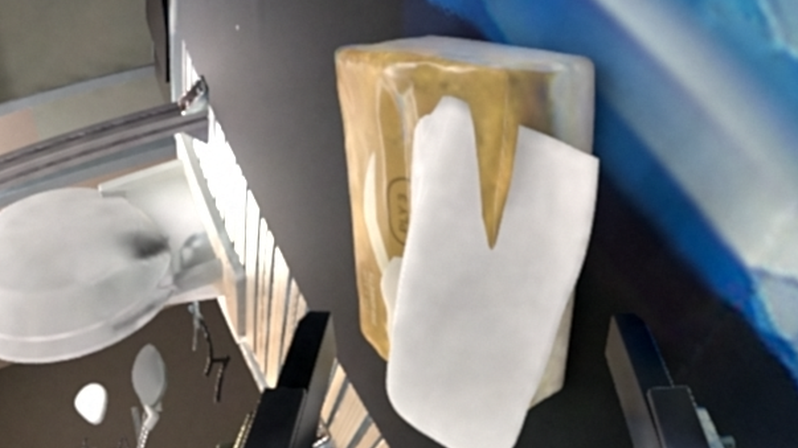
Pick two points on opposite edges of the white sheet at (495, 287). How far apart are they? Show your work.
Actual size ≈ 5.4 cm
Edge pixels: (399, 276), (570, 296)
Apparent size = √((570 − 399)² + (296 − 276)²) = 172 px
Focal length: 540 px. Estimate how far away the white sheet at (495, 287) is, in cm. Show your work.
Distance = focal length × actual size ÷ apparent size = 540 × 5.4 ÷ 172 = 17.0 cm
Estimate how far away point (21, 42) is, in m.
1.302
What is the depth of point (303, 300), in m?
0.497
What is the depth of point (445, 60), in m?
0.155
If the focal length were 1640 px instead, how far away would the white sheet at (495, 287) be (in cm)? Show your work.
Distance = focal length × actual size ÷ apparent size = 1640 × 5.4 ÷ 172 = 51.5 cm
